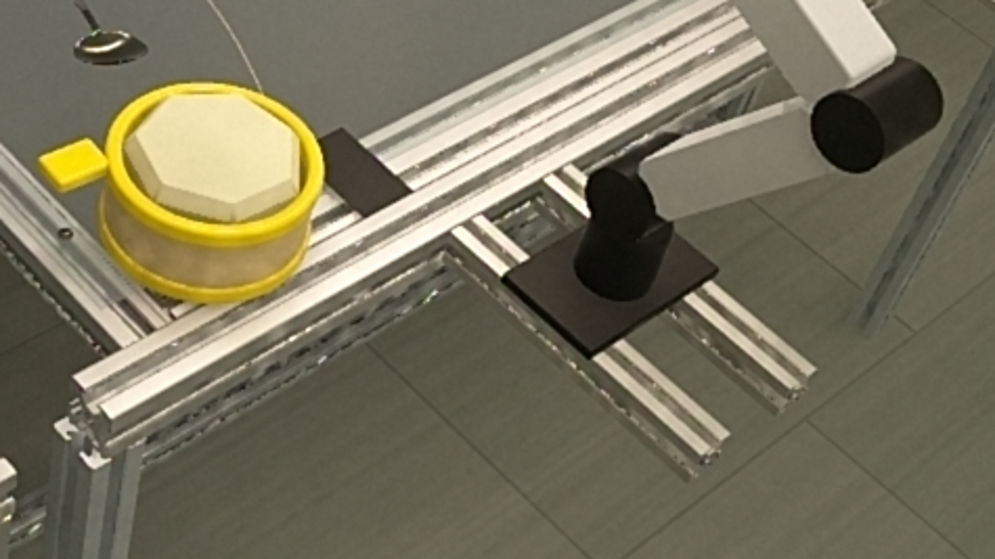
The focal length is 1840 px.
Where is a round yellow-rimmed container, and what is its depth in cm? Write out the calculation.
Location: (210, 237)
Opposite edges: (134, 101), (283, 282)
Span in the image = √((283 - 134)² + (282 - 101)²) = 234 px
Real span ≈ 14.5 cm
Distance from the camera = focal length · real span / span in the image = 1840 · 14.5 / 234 = 114.0 cm
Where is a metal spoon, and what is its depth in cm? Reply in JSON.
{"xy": [107, 53], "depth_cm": 126.3}
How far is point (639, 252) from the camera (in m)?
1.14
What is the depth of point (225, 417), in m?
1.86
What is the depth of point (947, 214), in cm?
214.9
